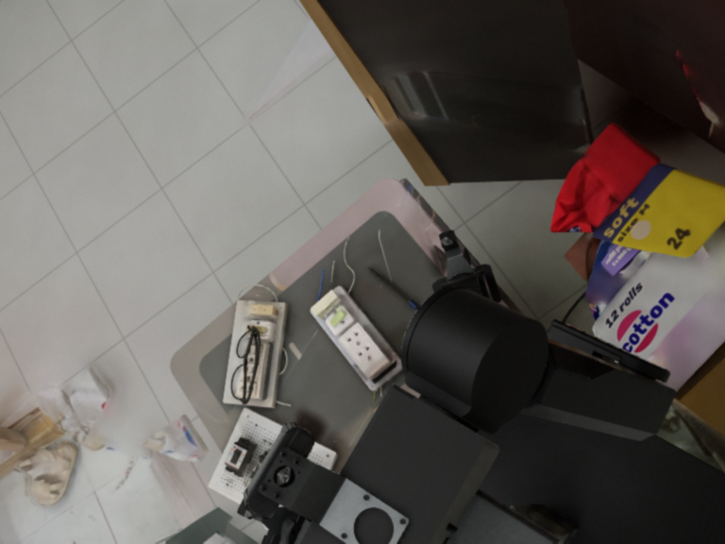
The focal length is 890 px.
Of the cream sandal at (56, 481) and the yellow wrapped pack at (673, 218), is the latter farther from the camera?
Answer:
Nope.
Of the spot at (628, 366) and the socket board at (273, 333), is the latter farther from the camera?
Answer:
Yep.
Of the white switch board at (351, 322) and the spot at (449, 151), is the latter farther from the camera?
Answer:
Yep.
